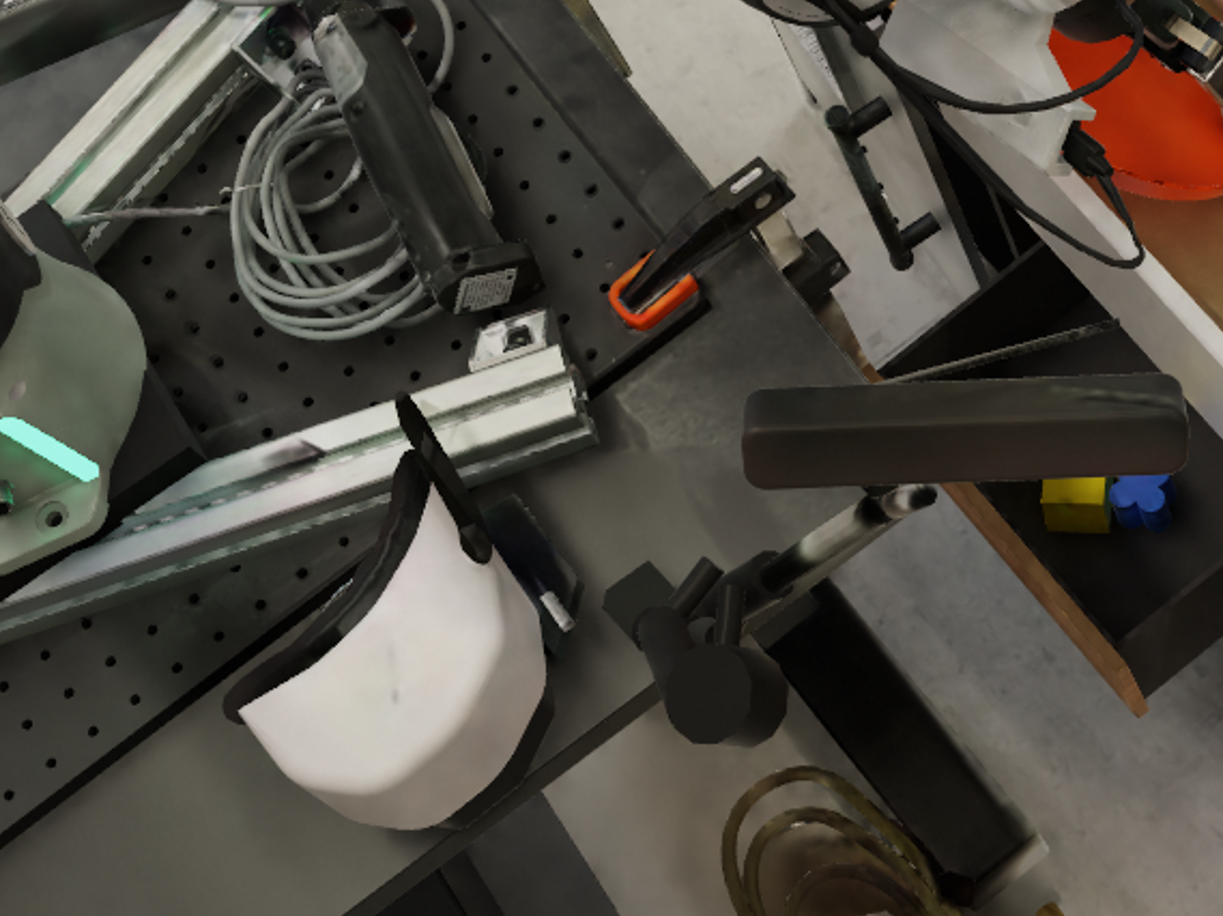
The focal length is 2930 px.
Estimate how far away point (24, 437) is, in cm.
135.1
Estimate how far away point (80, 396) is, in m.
1.385
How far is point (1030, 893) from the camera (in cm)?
205.9
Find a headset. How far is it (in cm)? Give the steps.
Location: (360, 699)
Edge pixels: (324, 803), (483, 522)
Apparent size = sqrt((483 - 324)^2 + (803 - 522)^2) = 323 px
Physical size: about 14.2 cm
Depth = focal length * physical size / apparent size = 2930 * 14.2 / 323 = 128.8 cm
